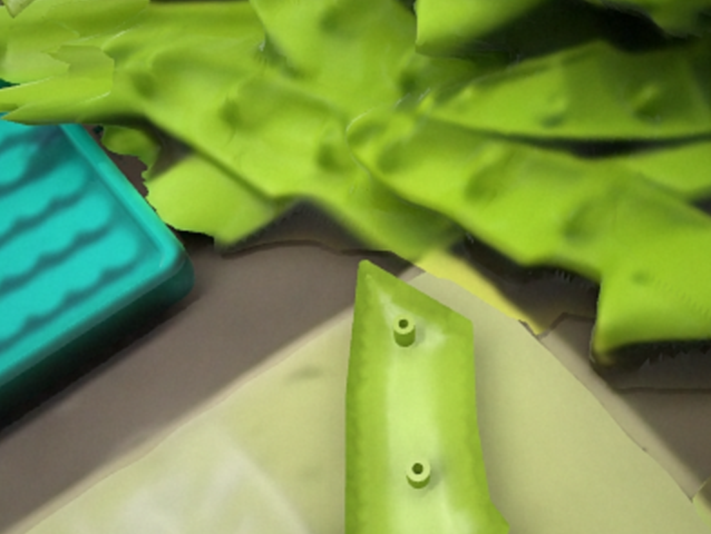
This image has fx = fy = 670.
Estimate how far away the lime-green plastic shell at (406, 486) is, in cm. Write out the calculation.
Actual size ≈ 3.2 cm
Opposite edges: (345, 486), (487, 486)
Apparent size = 487 - 345 = 142 px
Distance = focal length × actual size / apparent size = 670 × 3.2 / 142 = 15.1 cm
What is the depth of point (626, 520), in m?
0.161
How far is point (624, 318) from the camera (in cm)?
17.1
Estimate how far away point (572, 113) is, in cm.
19.9
